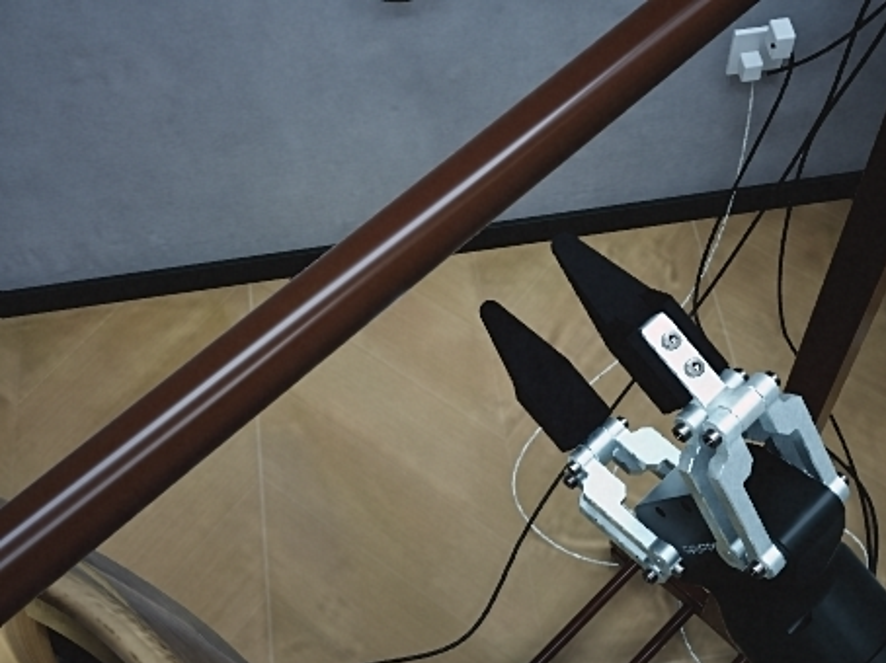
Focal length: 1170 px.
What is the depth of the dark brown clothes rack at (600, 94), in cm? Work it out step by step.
Actual span ≈ 2.4 cm
Edges: (327, 251), (379, 313)
Span in pixels = √((379 − 327)² + (313 − 251)²) = 81 px
Depth = focal length × actual span / span in pixels = 1170 × 2.4 / 81 = 34.7 cm
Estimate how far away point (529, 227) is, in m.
2.052
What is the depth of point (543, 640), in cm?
173.9
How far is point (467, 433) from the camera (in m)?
1.912
